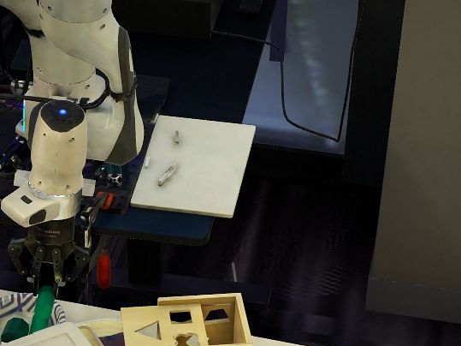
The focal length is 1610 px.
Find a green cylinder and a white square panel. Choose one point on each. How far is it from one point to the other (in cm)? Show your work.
Green cylinder: pixel (44, 303), depth ≈ 266.6 cm
White square panel: pixel (206, 183), depth ≈ 290.8 cm
Gap in the image plane ≈ 32.8 cm
Depth gap = 290.8 - 266.6 = 24.2 cm
Straight-line distance = √(gap in the image plane² + depth gap²) = √(32.8² + 24.2²) = 40.8 cm
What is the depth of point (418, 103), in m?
3.714
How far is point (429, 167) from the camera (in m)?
3.809
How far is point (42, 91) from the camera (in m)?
2.832
